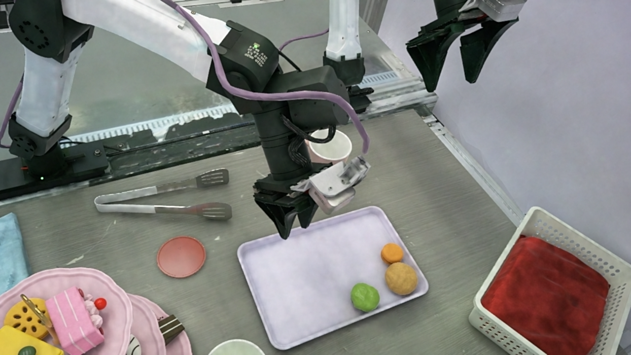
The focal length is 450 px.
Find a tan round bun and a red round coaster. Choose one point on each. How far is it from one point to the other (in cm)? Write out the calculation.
Tan round bun: pixel (394, 274), depth ≈ 79.3 cm
Red round coaster: pixel (172, 260), depth ≈ 77.4 cm
Difference in the image plane ≈ 38.8 cm
Depth difference = 79.3 - 77.4 = 1.9 cm
Distance = sqrt(difference in the image plane^2 + depth difference^2) = sqrt(38.8^2 + 1.9^2) = 38.8 cm
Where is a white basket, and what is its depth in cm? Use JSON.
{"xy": [615, 329], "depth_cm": 75.1}
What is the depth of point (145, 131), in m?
0.951
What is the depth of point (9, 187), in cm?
78.7
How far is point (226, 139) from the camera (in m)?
0.978
